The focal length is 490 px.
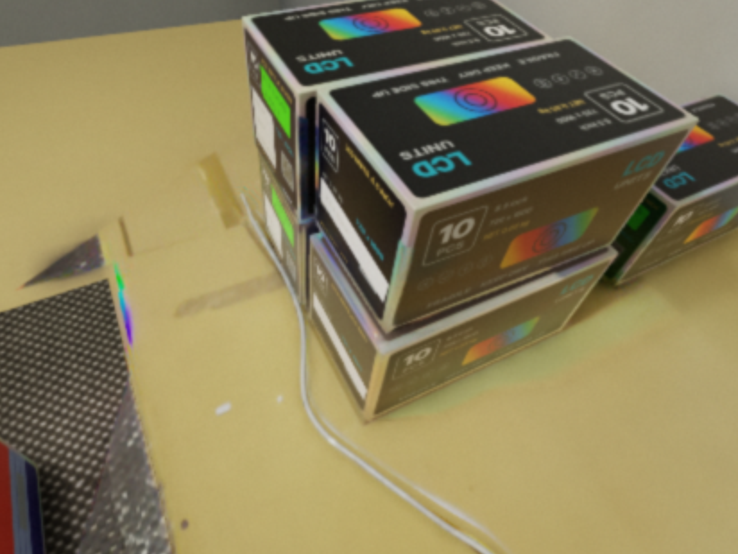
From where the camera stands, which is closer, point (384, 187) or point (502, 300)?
point (384, 187)

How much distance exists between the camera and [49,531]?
0.27 m

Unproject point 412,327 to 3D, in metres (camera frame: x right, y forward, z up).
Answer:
(0.025, 0.279, -0.028)

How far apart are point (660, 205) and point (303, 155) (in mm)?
271

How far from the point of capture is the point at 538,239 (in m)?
0.28

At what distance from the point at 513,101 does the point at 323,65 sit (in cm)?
10.4

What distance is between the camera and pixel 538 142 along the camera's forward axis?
0.24 meters

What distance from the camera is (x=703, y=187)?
1.258ft

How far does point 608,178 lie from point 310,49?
17.7 centimetres

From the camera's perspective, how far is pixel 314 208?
0.32 metres

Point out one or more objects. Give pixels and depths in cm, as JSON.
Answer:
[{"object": "black box", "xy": [563, 169], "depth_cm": 23.4}, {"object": "product box", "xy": [439, 352], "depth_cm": 30.7}]

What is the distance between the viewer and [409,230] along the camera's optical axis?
0.21m

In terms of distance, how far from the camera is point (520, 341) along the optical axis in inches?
14.69

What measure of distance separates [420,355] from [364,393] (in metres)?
0.05

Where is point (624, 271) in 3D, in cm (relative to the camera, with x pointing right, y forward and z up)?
(21.3, 42.3, 0.4)

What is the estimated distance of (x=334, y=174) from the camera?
10.48 inches

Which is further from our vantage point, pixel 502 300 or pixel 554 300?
pixel 554 300
